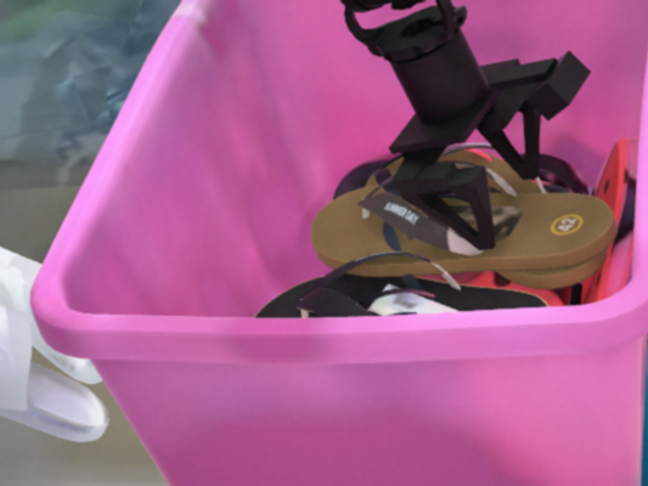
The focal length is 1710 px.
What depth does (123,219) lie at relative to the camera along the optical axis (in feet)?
3.940

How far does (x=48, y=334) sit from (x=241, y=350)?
0.130 m

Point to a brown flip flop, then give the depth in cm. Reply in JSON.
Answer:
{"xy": [578, 273], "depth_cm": 126.8}

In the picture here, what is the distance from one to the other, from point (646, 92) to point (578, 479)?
0.257 m

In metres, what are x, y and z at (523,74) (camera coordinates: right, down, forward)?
(0.140, -0.118, 1.204)

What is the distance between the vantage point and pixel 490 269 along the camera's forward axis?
1.296 metres

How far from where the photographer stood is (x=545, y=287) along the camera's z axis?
127.8 centimetres

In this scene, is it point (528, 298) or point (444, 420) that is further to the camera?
point (528, 298)

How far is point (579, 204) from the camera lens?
4.277ft

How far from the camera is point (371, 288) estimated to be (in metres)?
1.354

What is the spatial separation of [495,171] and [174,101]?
278 millimetres

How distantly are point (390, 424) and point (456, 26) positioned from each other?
0.298m

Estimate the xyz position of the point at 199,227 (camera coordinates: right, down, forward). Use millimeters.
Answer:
(-95, -12, 1319)

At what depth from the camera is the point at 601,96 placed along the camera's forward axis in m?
1.463

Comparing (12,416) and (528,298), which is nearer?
(528,298)

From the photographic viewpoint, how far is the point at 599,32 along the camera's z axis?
143.4cm

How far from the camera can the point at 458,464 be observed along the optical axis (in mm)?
1098

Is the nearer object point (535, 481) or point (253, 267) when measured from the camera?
point (535, 481)
